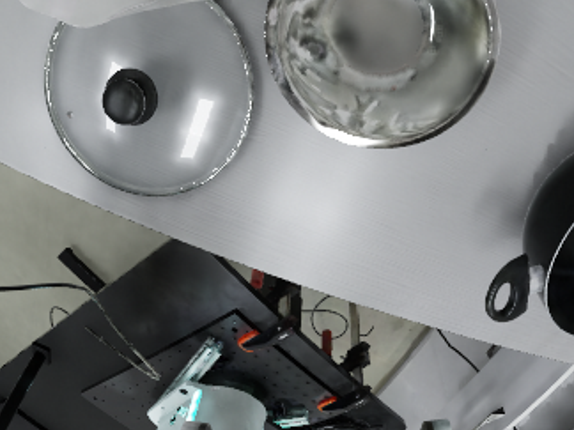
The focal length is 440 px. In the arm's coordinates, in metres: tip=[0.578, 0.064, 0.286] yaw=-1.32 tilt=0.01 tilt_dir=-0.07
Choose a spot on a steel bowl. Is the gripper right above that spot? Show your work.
Steel bowl: pixel (360, 9)
Spot straight below the gripper: (320, 107)
Offset right in the image ≈ 0.038 m
Offset up in the image ≈ 0.085 m
Image right, in the arm's axes = (cos(yaw), sin(yaw)) = (cos(-1.32), sin(-1.32)) = (0.248, -0.969)
Image up, in the arm's axes = (-sin(yaw), cos(yaw)) = (0.969, 0.248)
Move = offset right * image right + offset up * image up = 0.038 * (0.248, -0.969) + 0.085 * (0.969, 0.248) = (0.092, -0.016) m
Goal = tip + move = (0.578, 0.064) + (0.092, -0.016) = (0.670, 0.048) m
Distance to move = sqrt(0.092^2 + (-0.016)^2) = 0.093 m
Lined up (within 0.02 m)? 0.093 >= 0.02, so no
